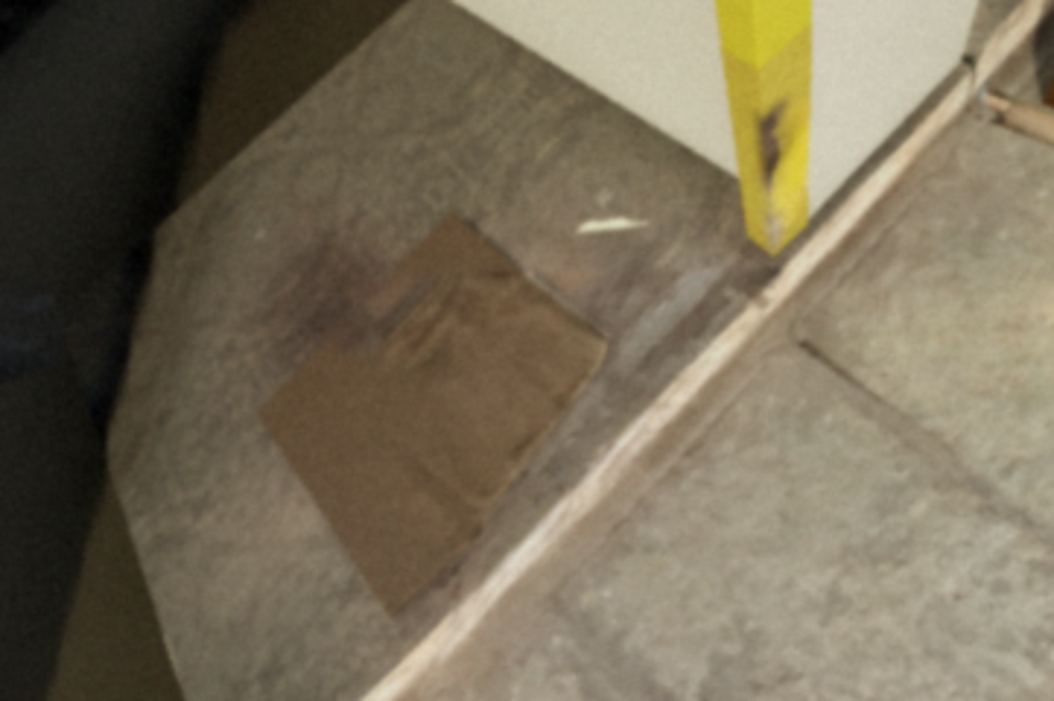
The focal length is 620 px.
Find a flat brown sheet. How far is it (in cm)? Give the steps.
Position in the image: (427, 433)
Opposite edges: (324, 518), (545, 289)
Span in the image = sqrt((545 - 324)^2 + (518 - 289)^2) = 318 px
True span: about 63.4 cm
Depth = focal length * true span / span in the image = 620 * 63.4 / 318 = 123.6 cm
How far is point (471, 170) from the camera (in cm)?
141.8
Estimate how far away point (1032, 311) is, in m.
1.018
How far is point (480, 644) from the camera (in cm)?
116.1
